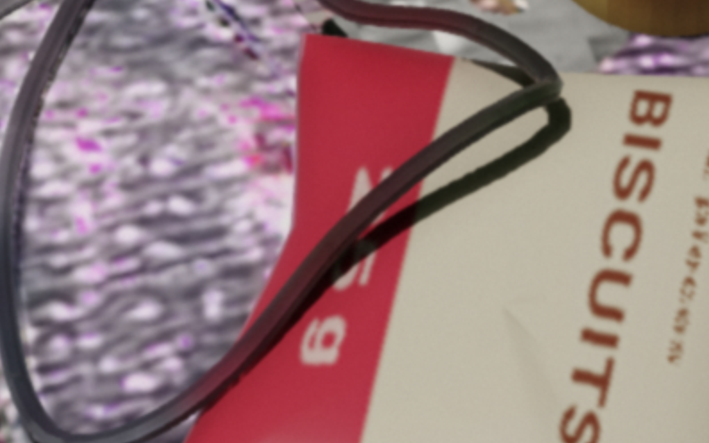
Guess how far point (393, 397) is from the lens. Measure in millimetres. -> 638 millimetres.
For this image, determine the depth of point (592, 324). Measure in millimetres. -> 645 millimetres.
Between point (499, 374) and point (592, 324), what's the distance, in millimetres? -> 19 millimetres.
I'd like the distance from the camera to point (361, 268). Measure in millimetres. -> 654 millimetres.
